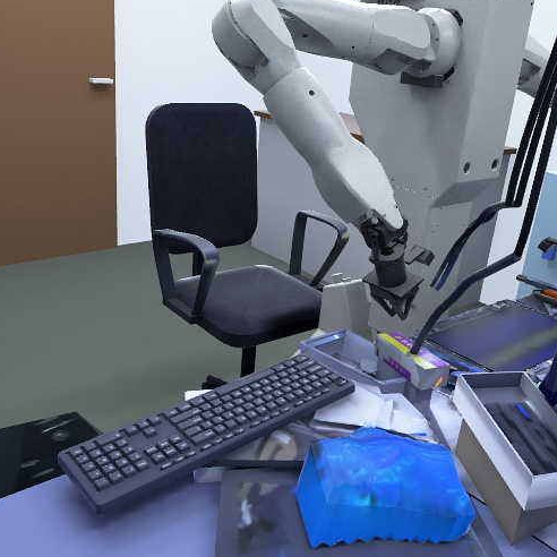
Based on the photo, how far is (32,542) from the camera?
0.77 metres

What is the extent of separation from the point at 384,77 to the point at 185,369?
61.24 inches

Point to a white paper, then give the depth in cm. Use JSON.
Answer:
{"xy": [356, 404], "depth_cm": 102.5}

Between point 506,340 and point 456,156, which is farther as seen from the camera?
point 456,156

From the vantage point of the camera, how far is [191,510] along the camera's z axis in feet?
2.77

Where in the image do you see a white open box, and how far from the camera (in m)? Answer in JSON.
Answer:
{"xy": [532, 425], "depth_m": 0.936}

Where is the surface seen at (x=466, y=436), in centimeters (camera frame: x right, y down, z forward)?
(29.0, 24.3, 97.9)

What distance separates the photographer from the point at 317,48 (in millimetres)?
1260

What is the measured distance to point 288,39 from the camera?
43.47 inches

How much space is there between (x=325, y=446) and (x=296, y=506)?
9.6 cm

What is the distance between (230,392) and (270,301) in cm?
109.3

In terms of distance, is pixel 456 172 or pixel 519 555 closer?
pixel 519 555

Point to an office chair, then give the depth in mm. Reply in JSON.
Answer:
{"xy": [219, 178], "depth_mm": 2284}

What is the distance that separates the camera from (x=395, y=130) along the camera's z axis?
1.61m

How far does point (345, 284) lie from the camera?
192.1cm

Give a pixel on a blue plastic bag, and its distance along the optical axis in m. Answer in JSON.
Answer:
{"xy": [406, 473], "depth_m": 0.860}

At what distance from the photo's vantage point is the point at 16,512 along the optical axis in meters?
0.81

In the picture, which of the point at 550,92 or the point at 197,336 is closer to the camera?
the point at 550,92

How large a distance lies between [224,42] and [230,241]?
130.2 centimetres

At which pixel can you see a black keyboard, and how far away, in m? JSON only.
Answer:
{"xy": [164, 433], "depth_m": 0.905}

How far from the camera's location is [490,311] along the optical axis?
1.54 meters

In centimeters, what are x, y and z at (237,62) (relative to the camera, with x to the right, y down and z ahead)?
(-7.4, -38.7, 114.2)
